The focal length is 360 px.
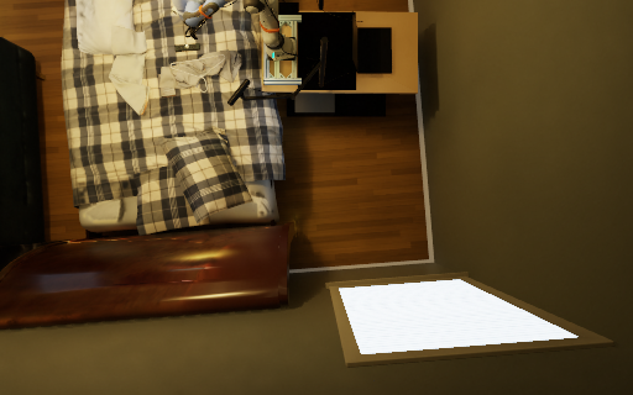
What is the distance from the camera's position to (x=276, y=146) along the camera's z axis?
2781 millimetres

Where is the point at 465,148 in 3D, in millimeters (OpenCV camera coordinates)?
(1007, -330, 2409)

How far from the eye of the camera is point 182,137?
257.5 centimetres

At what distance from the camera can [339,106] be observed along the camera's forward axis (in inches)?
129.43

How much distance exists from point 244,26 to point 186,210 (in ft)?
4.70

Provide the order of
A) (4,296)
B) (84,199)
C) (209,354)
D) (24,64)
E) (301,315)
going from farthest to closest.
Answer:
(24,64) > (84,199) > (4,296) > (301,315) > (209,354)

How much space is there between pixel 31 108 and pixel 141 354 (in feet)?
8.73

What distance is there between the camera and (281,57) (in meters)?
2.56

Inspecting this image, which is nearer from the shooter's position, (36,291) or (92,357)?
(92,357)

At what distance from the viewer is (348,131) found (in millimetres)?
3331

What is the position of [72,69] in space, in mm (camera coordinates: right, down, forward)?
(-1825, -957, 2665)

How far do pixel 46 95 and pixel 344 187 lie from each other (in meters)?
2.89

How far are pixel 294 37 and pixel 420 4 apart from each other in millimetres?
1274

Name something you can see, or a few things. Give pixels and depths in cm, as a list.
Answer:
- plaid pillow (197, 180): 239.9 cm
- flat black slab (370, 47): 260.8 cm
- crumpled cloth (199, 68): 265.6 cm

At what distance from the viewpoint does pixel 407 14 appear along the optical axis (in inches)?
103.86

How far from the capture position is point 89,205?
2655 millimetres

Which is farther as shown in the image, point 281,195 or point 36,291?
point 281,195

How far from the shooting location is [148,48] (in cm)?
269.2
